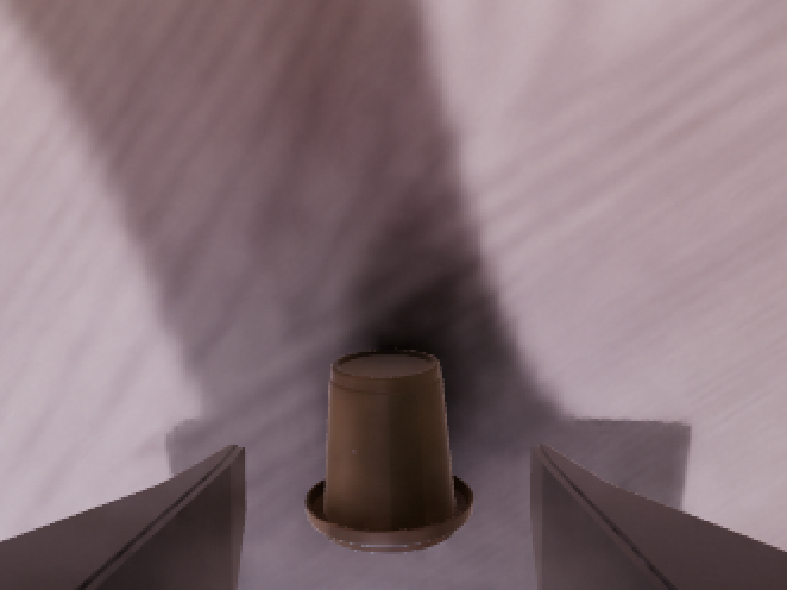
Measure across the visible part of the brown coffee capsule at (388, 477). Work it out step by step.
Actual size ≈ 3.8 cm
Edges: (388, 350), (388, 554)
Size in pixels = 554 - 350 = 204 px
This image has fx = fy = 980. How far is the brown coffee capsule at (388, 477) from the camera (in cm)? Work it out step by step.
Distance from the camera = focal length * actual size / size in pixels = 980 * 3.8 / 204 = 18.3 cm
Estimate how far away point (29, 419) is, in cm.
19.3
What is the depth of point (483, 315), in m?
0.180
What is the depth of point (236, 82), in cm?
16.1
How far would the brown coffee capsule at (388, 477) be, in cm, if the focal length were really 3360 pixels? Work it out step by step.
Distance from the camera = focal length * actual size / size in pixels = 3360 * 3.8 / 204 = 62.6 cm
